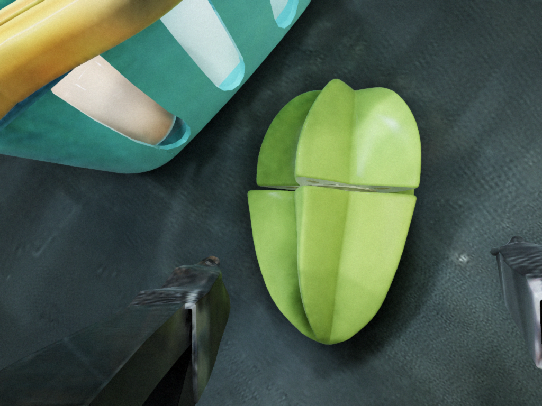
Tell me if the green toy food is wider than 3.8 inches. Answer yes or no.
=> no
